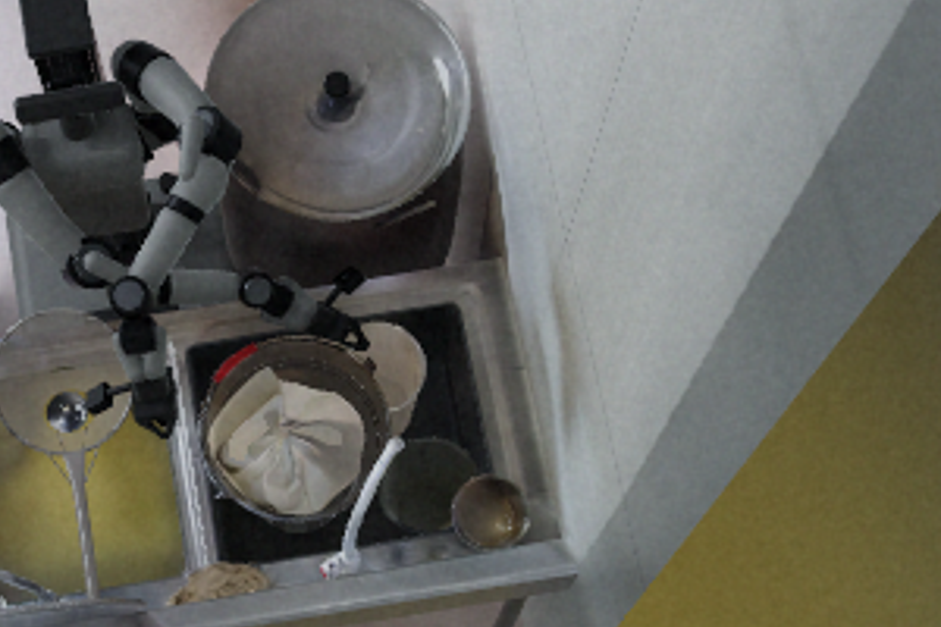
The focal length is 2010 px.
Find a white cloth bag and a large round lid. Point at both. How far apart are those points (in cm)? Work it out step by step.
White cloth bag: at (305, 468), depth ≈ 339.1 cm
Large round lid: at (337, 83), depth ≈ 340.1 cm
Offset across the image ≈ 65.5 cm
Depth offset = 340.1 − 339.1 = 1.0 cm
Straight-line distance = √(offset across the image² + depth offset²) = √(65.5² + 1.0²) = 65.5 cm
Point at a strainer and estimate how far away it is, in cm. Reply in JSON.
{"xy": [14, 358], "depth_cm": 355.6}
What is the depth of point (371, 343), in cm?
366.1
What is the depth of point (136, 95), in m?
3.290
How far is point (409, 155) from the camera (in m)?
3.404
